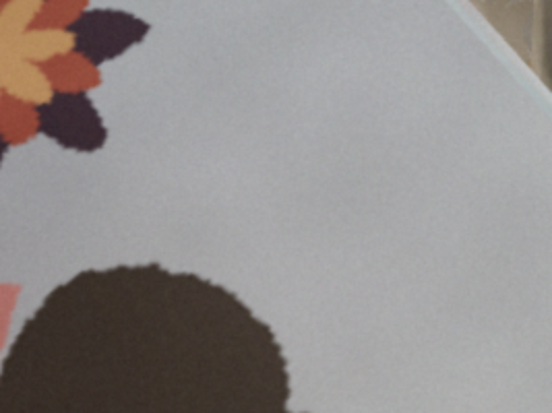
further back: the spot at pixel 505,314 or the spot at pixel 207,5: the spot at pixel 207,5
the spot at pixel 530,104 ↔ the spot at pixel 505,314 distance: 22 millimetres
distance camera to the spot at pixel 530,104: 135 millimetres
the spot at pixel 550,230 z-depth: 127 millimetres
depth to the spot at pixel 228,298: 125 millimetres
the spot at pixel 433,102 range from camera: 136 millimetres
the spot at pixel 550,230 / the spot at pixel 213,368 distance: 29 millimetres
